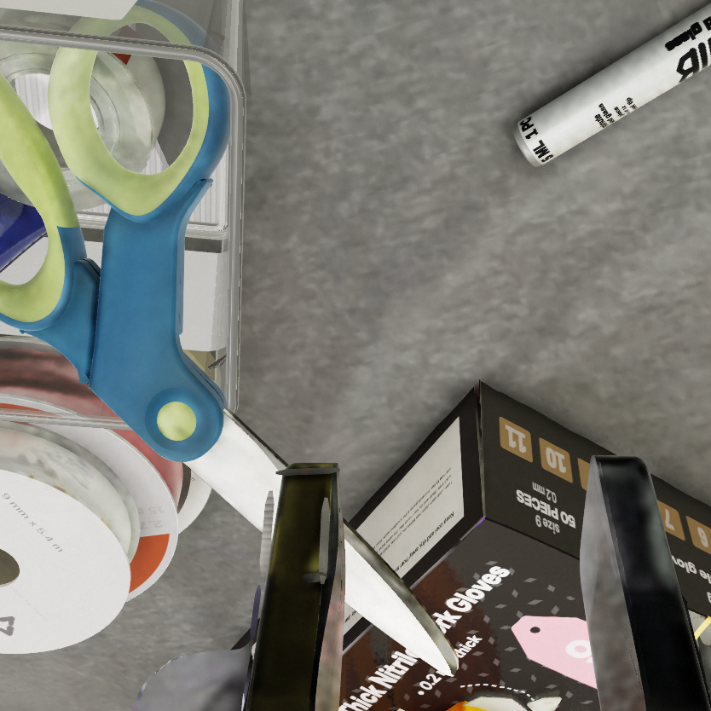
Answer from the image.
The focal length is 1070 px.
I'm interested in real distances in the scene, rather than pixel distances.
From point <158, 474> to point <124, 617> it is 140mm.
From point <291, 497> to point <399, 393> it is 228mm.
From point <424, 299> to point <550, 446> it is 68mm.
